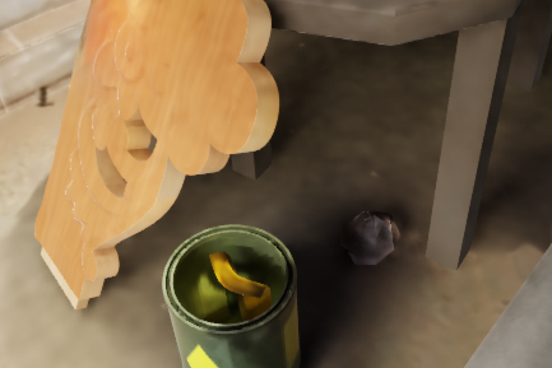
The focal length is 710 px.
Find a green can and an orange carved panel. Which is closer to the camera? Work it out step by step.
Green can: at (227, 280), depth ≈ 58.9 cm
Orange carved panel: at (203, 99), depth ≈ 50.9 cm
Compare the depths: 50.9 < 58.9
Closer: orange carved panel
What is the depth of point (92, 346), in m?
0.690
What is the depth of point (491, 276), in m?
0.709
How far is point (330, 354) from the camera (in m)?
0.662
